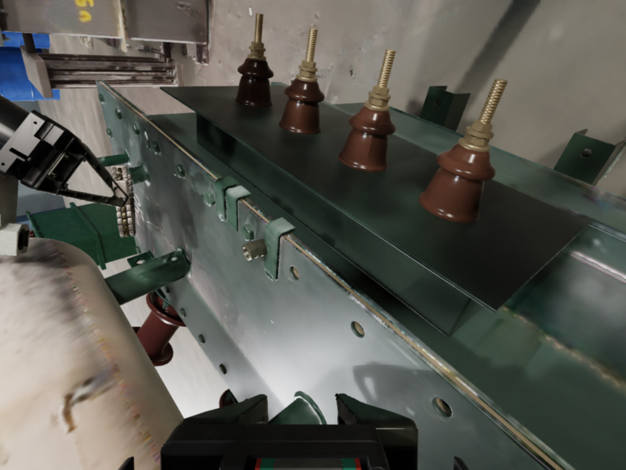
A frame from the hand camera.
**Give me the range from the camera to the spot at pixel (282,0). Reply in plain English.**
From the viewpoint of this photo, the spot at pixel (282,0) is 1323 millimeters away.

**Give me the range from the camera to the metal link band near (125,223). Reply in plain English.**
From the viewpoint of this photo, the metal link band near (125,223) is 389 millimeters away.

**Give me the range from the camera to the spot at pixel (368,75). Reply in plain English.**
From the viewpoint of this photo, the spot at pixel (368,75) is 1138 millimeters away.

